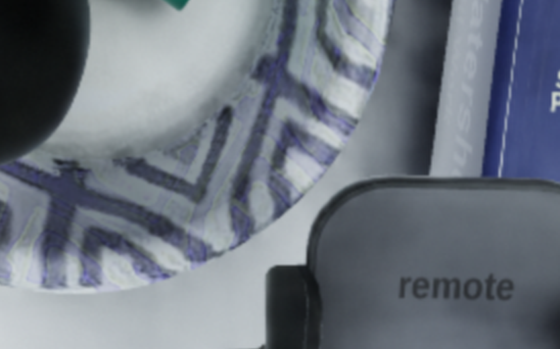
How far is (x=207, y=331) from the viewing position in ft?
0.923

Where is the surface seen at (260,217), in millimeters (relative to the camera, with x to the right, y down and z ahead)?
(-4, 10, 235)

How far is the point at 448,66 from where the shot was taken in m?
0.259

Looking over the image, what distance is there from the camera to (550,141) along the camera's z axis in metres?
0.223

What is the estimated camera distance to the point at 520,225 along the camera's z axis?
0.160 meters

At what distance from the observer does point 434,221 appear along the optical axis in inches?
6.26

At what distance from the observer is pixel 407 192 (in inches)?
6.20

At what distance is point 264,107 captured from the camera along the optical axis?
251 mm

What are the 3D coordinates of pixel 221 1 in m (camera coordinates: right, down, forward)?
(-0.014, -0.043, 0.259)

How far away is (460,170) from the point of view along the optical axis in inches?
9.43

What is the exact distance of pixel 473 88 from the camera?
0.765 feet

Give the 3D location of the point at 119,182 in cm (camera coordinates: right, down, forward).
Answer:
(-4.0, 0.2, 25.9)
